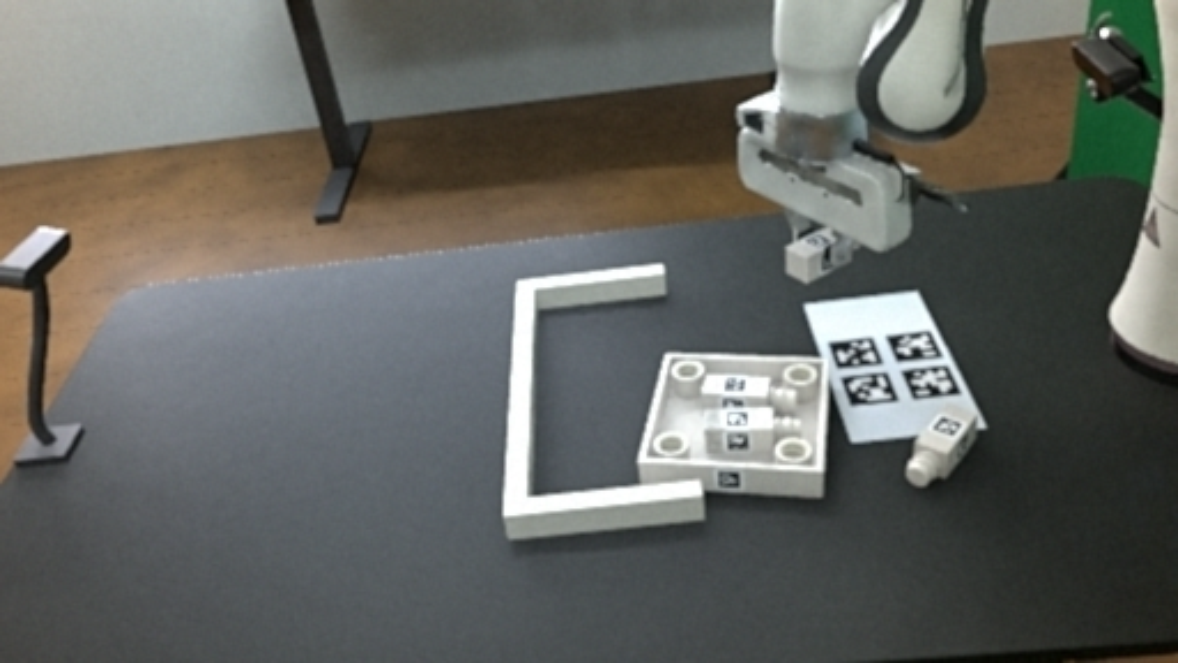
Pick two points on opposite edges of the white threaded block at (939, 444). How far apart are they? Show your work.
Physical size ≈ 4.0 cm
Edges: (922, 432), (959, 459)
Size in pixels = √((959 - 922)² + (459 - 432)²) = 46 px
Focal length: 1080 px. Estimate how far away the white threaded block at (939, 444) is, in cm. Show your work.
Distance from the camera = focal length · physical size / size in pixels = 1080 · 4.0 / 46 = 93.9 cm
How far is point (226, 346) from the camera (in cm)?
126.5
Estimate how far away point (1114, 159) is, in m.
2.17
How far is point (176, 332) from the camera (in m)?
1.30
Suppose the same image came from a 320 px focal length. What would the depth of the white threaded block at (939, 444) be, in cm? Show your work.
Distance from the camera = focal length · physical size / size in pixels = 320 · 4.0 / 46 = 27.8 cm
